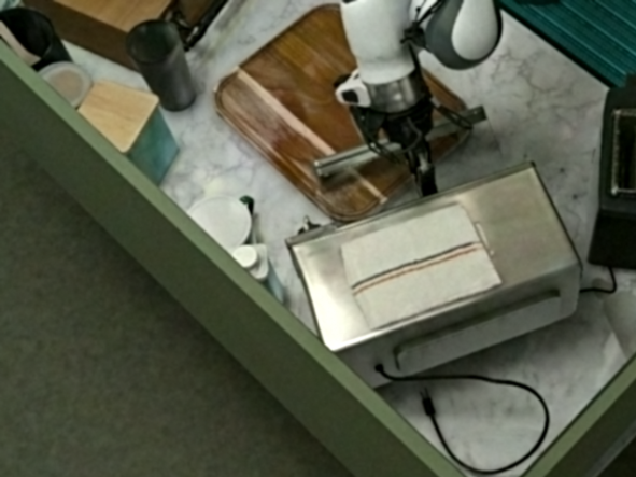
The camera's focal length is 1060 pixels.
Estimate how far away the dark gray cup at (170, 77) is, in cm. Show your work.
Physical span ≈ 17.1 cm
Opposite edges: (142, 21), (186, 109)
Span in pixels = √((186 - 142)² + (109 - 21)²) = 98 px
Depth = focal length · physical span / span in pixels = 1060 · 17.1 / 98 = 185.0 cm
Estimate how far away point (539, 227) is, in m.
1.51
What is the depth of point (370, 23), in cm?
140.3
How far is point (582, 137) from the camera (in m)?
1.81
